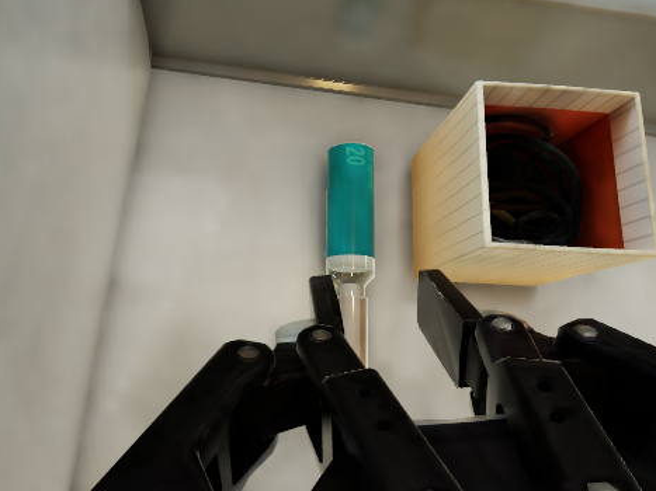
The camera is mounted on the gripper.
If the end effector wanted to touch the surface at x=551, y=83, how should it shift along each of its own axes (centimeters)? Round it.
11 centimeters right / 7 centimeters up / 11 centimeters forward
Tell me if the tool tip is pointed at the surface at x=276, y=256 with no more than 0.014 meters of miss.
no
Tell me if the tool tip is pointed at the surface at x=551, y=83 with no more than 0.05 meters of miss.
no
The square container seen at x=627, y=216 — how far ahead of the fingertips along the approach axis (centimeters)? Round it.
about 2 centimeters
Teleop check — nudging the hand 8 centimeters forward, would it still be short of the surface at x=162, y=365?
no
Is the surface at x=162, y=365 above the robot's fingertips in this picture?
no
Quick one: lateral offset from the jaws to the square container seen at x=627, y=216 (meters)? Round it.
0.10 meters right
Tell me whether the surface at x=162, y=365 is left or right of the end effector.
left
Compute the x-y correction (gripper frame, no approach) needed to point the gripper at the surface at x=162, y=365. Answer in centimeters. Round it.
9 centimeters left / 6 centimeters down
